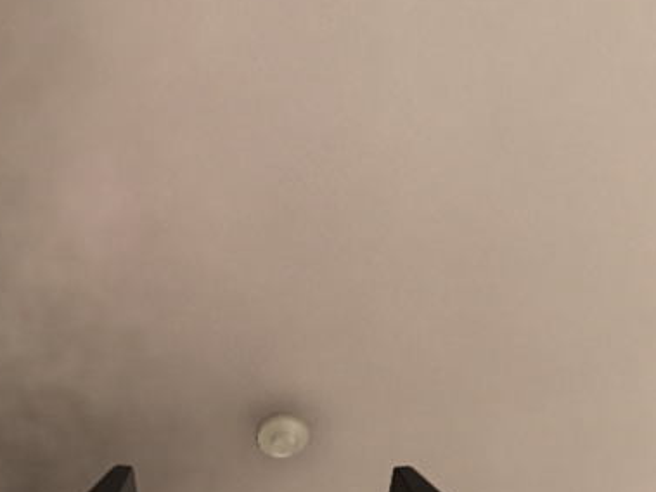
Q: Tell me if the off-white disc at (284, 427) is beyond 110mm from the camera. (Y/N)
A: Y.
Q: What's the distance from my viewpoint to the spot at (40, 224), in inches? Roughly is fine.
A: 5in.
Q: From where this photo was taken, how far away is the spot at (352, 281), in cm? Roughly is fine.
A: 15cm.
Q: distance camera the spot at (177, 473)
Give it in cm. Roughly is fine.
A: 16cm.
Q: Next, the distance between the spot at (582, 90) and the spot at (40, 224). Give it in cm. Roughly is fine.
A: 12cm.
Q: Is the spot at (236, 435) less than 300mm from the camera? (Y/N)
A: Y.
